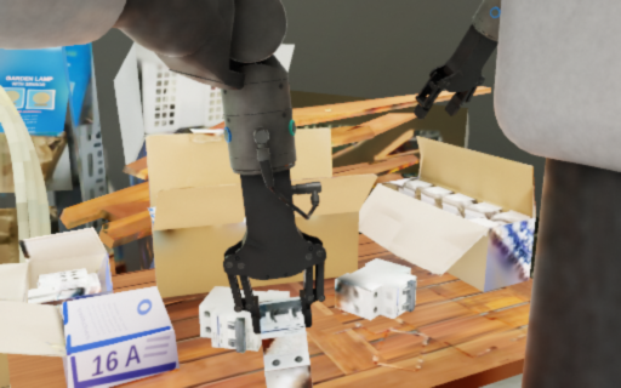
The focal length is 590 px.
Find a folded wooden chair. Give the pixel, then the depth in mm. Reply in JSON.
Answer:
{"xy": [121, 207], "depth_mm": 1080}

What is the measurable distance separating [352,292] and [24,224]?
0.678m

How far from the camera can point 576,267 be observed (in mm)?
383

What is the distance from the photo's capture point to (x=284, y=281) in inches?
31.98

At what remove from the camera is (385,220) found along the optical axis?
905 millimetres

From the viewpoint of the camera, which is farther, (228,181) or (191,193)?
(228,181)

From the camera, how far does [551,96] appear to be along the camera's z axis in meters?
0.353

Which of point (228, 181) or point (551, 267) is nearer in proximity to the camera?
point (551, 267)

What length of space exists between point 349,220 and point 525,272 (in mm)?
252

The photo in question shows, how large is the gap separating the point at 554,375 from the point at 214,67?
32.2 centimetres

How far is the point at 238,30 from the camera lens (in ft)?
1.456

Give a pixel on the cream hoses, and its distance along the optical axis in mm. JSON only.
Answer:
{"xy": [39, 181], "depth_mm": 1101}

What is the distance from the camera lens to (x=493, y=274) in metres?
0.786

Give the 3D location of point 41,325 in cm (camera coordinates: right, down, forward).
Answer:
(-27.0, 13.2, 59.6)

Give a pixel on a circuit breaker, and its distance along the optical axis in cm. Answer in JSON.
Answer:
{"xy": [278, 351], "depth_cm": 51.8}

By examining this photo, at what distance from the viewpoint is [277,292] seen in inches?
27.31

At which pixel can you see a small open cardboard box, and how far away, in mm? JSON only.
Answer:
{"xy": [124, 346], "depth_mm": 568}

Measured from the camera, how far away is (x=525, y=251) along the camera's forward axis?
31.75 inches

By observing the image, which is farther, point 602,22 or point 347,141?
point 347,141

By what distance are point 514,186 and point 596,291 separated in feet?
1.510

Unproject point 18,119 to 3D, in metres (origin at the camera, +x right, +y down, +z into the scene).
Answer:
(-0.546, -0.140, 1.111)
